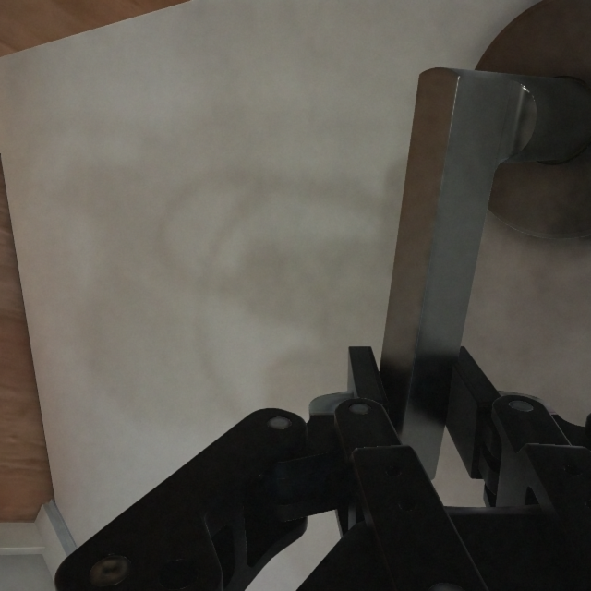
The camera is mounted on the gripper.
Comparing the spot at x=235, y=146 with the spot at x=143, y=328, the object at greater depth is the spot at x=143, y=328.
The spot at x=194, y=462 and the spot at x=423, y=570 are 2 inches apart.
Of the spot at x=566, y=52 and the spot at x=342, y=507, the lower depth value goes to the spot at x=342, y=507.
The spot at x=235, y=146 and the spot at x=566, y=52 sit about 8 inches from each other.
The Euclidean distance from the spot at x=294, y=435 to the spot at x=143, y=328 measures 16 inches.
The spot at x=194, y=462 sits 4 inches from the camera.
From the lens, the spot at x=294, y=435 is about 5 inches away.
